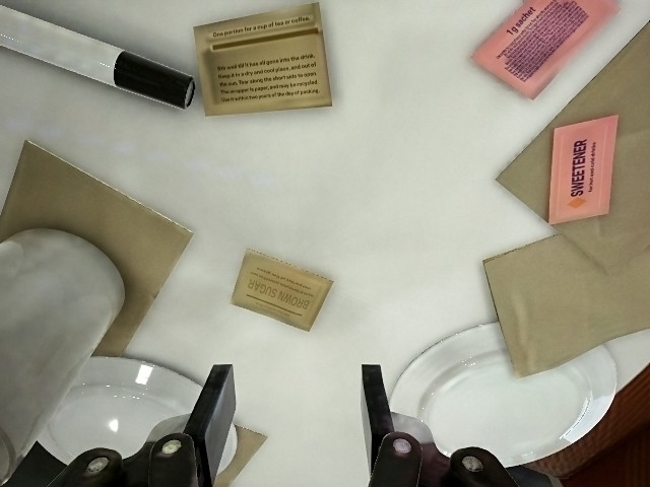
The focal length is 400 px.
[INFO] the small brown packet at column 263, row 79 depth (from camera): 8 inches
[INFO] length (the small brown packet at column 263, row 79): 3 inches
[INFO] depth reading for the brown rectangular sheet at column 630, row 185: 10 inches
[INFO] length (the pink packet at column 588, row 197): 2 inches
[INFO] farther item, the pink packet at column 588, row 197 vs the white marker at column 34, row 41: The pink packet
